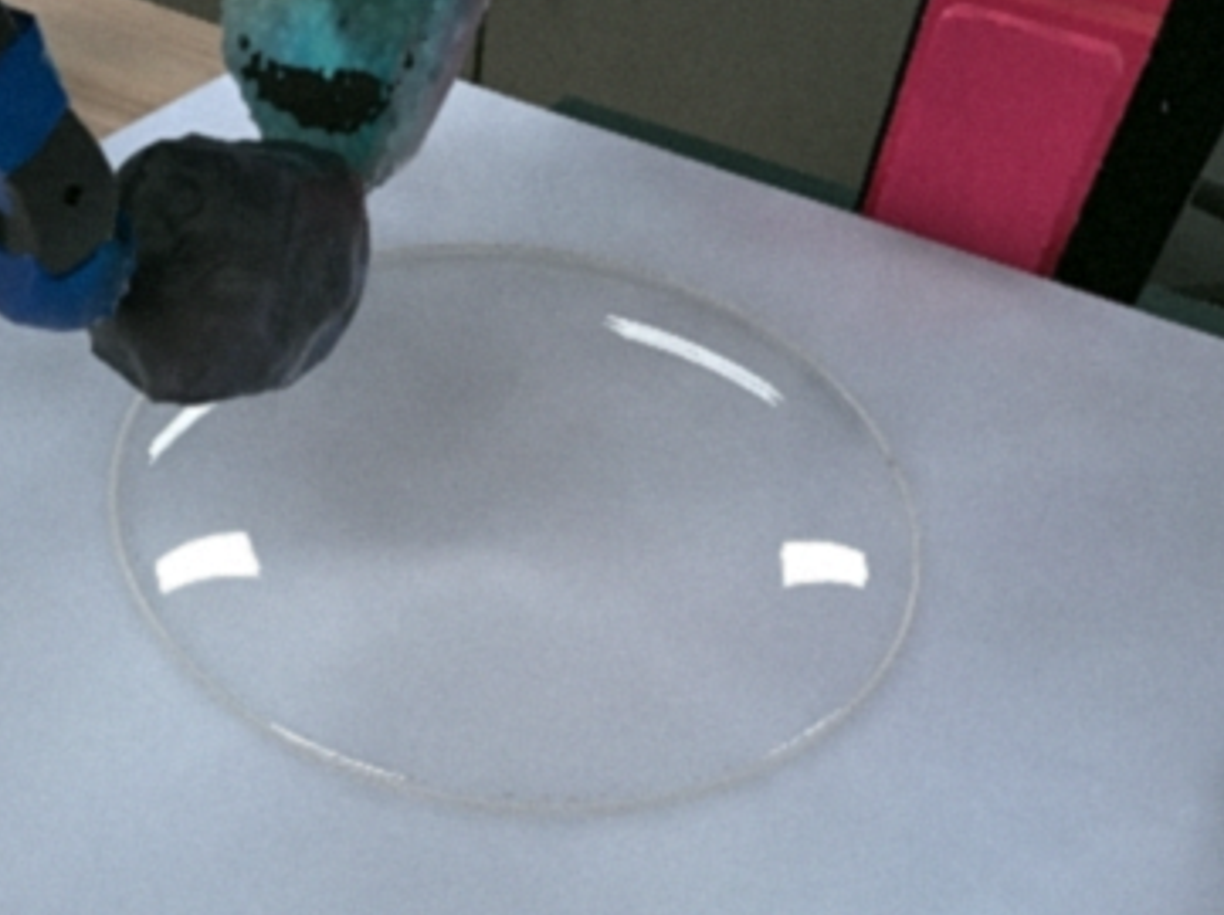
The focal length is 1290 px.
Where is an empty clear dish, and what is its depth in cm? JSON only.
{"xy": [639, 598], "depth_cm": 13.5}
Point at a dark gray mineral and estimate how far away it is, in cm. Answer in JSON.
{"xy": [262, 221], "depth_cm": 11.4}
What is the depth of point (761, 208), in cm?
21.0
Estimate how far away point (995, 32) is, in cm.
18.7
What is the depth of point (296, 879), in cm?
11.2
